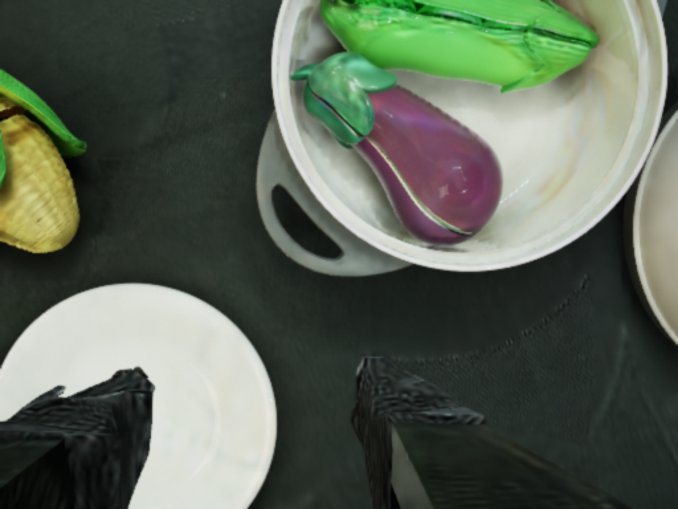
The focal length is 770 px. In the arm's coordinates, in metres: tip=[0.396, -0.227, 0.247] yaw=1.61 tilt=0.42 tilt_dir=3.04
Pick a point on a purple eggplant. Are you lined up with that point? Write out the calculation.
Purple eggplant: at (461, 174)
Where the gripper would land: (277, 280)
Offset right in the picture ≈ 0.059 m
Offset up in the picture ≈ 0.037 m
Picture right, in the arm's axes = (cos(yaw), sin(yaw)) = (cos(1.61), sin(1.61)) = (-0.039, 0.999)
Picture up, in the arm's axes = (-sin(yaw), cos(yaw)) = (-0.999, -0.039)
Move = offset right * picture right + offset up * picture up = 0.059 * (-0.039, 0.999) + 0.037 * (-0.999, -0.039) = (-0.039, 0.057) m
New position = tip + move = (0.396, -0.227) + (-0.039, 0.057) = (0.357, -0.170) m
Distance to move = sqrt((-0.039)^2 + 0.057^2) = 0.069 m
Lined up (within 0.02 m)? 0.069 >= 0.02, so no
